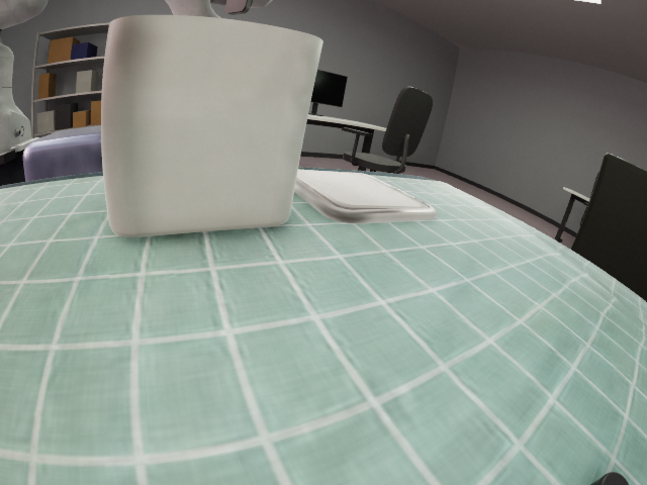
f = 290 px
the point at (x=179, y=381) z distance from camera: 8cm
the white bin @ (x=207, y=162) z distance from camera: 15cm
the point at (x=318, y=202) z distance from camera: 25cm
the point at (x=308, y=297) z distance from camera: 14cm
the point at (x=266, y=254) z distance from camera: 17cm
the point at (x=224, y=159) z distance from camera: 16cm
